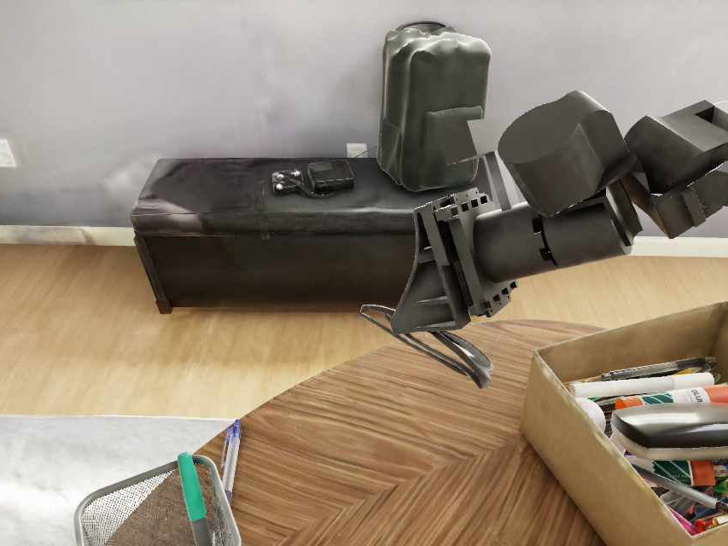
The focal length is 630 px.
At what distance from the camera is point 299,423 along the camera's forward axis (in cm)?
63.9

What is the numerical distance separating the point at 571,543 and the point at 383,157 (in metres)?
1.748

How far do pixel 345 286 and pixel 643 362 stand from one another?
5.266 feet

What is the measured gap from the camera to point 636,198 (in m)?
0.450

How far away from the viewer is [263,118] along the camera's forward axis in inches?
91.09

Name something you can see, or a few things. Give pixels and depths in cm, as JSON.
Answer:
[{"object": "black glasses case", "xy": [666, 433], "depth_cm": 49.8}, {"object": "black sunglasses", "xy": [478, 377], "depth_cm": 49.3}, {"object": "white marker", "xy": [654, 383], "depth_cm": 59.0}, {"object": "mesh pen cup", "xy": [114, 487], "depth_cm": 44.9}, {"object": "rucksack", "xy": [414, 91], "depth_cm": 190.4}]

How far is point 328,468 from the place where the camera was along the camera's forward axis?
0.594m

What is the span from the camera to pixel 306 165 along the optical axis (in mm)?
2241

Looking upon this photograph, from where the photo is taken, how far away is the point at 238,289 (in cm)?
223.2

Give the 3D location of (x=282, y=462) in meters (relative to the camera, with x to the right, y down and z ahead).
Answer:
(-0.077, 0.181, 0.600)

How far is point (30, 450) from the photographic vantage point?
1.233 m

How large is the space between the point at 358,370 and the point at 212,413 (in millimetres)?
1340

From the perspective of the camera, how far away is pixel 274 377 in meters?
2.035

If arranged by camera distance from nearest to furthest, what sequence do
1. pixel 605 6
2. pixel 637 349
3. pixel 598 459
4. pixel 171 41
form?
pixel 598 459, pixel 637 349, pixel 605 6, pixel 171 41

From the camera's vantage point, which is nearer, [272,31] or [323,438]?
[323,438]

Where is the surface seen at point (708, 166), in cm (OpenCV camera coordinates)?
(22.8, -7.0, 41.0)

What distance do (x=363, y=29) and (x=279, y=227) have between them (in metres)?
0.722

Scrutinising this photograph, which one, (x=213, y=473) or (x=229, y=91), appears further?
(x=229, y=91)
